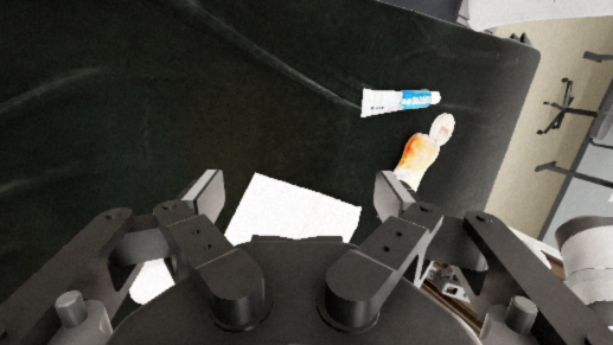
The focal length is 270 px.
By my estimate, the drink bottle at <427, 149> is 56 centimetres from the camera.
Going straight from the drink bottle at <427, 149> to the surface at <20, 147> covers 62 centimetres.
From the lens, the surface at <393, 153> is about 60 centimetres away.
By my estimate, the surface at <266, 264> is 8 centimetres from the camera.
The estimated depth of the surface at <20, 147> from the camera is 26 centimetres.
The z-distance from the camera to the surface at <485, 19> is 55 centimetres.
In the real scene, the surface at <393, 153> and the surface at <306, 34> are separated by 33 centimetres, point to point.
A straight line from the surface at <485, 19> to the surface at <272, 53> would be 48 centimetres long.
